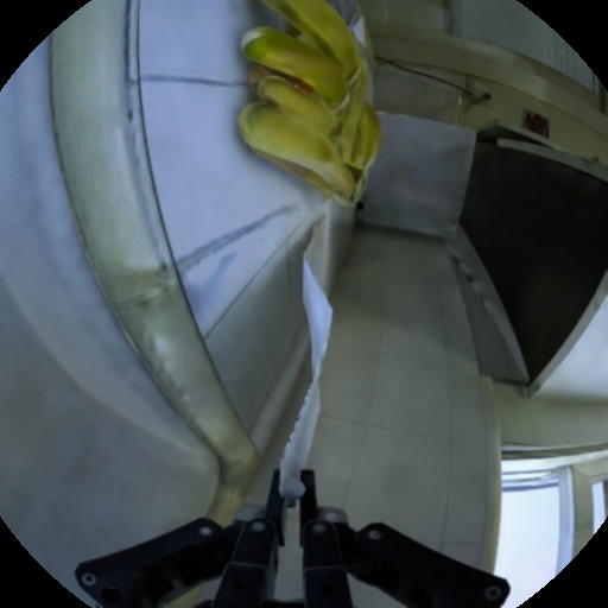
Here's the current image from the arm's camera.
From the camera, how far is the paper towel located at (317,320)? Approximately 14.2 cm.
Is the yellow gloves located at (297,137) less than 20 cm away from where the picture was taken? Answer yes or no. Yes.
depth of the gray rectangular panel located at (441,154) Approximately 44.6 cm.
